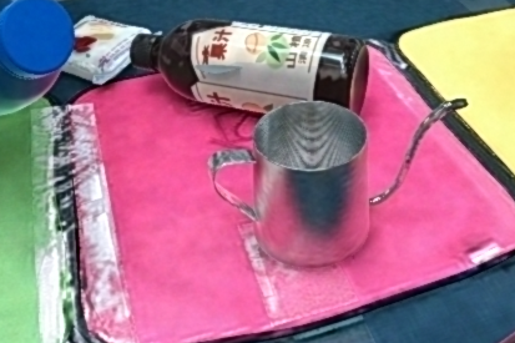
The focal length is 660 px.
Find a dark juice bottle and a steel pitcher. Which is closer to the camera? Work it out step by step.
Dark juice bottle: at (284, 77), depth ≈ 46.9 cm
Steel pitcher: at (312, 206), depth ≈ 35.3 cm
Compare the depths: 35.3 < 46.9
Closer to the camera: steel pitcher
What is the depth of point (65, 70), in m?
0.590
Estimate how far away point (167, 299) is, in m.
0.368
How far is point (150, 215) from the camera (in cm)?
43.0
